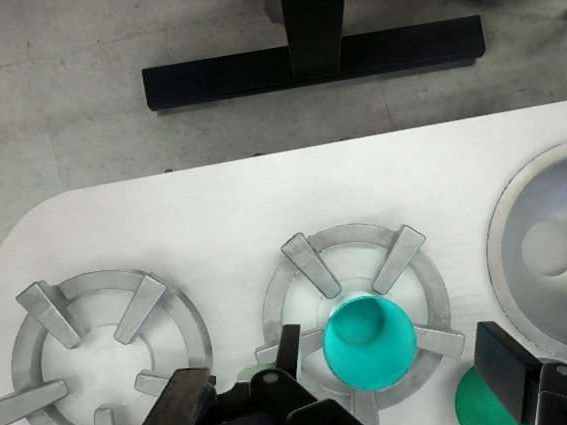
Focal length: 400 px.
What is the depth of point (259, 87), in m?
0.696
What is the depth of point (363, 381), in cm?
21.3
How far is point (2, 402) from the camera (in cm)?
25.1
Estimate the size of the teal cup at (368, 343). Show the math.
True span ≈ 4.9 cm
Edges: (354, 388), (384, 298)
Span in the image = √((384 − 354)² + (388 − 298)²) = 95 px
